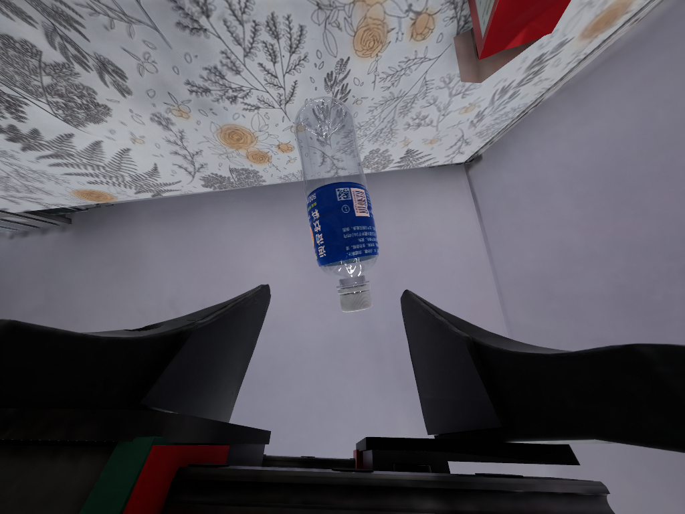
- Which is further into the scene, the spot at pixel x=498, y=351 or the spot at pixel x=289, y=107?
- The spot at pixel x=289, y=107.
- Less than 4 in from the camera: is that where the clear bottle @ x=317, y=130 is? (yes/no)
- No.
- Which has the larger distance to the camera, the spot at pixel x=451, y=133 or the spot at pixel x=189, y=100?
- The spot at pixel x=451, y=133.
